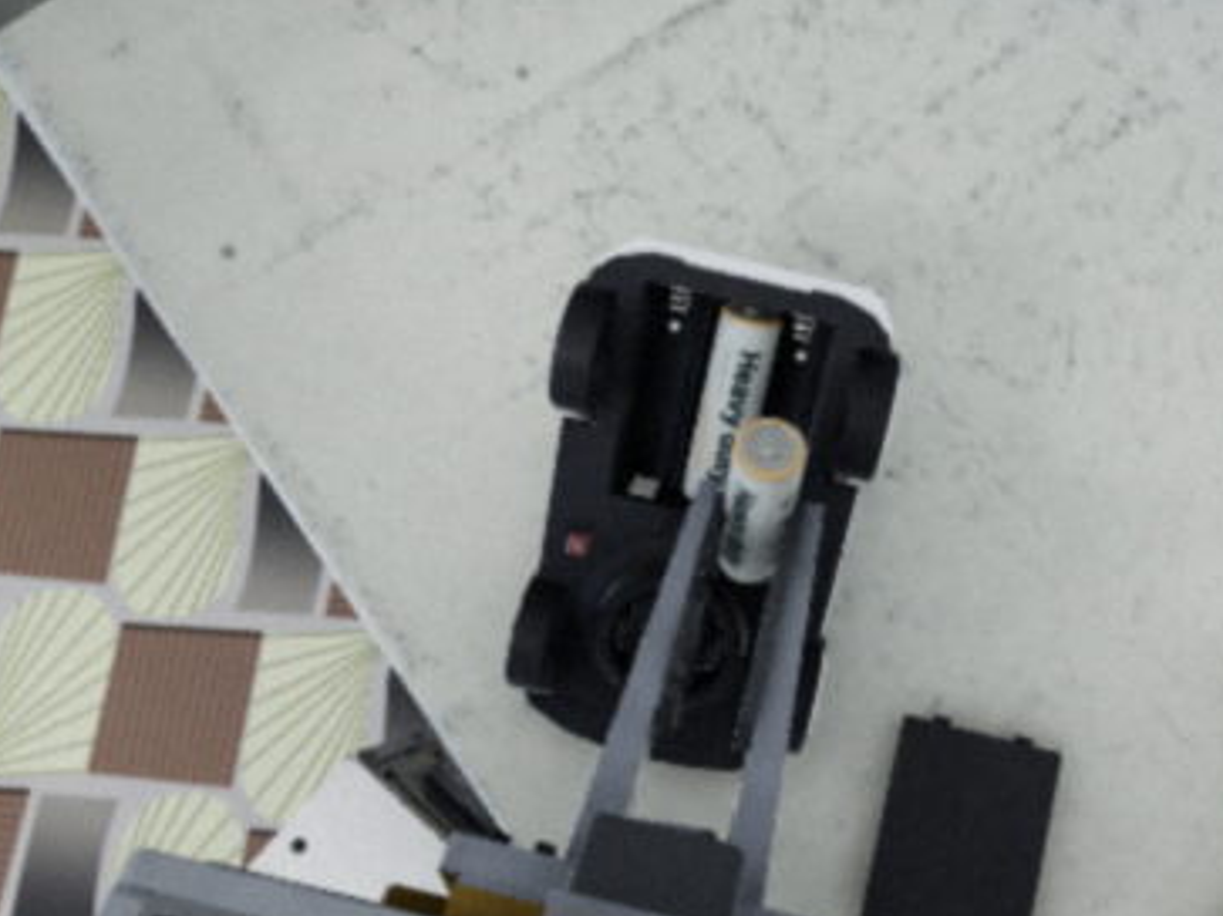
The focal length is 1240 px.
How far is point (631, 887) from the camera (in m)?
0.17
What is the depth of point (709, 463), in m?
0.29
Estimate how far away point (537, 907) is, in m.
0.20
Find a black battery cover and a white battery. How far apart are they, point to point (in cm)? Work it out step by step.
Black battery cover: pixel (958, 782), depth ≈ 33.4 cm
White battery: pixel (749, 560), depth ≈ 26.5 cm
Gap across the image ≈ 8.8 cm
Depth gap = 33.4 - 26.5 = 6.9 cm
Straight-line distance = √(gap across the image² + depth gap²) = √(8.8² + 6.9²) = 11.2 cm
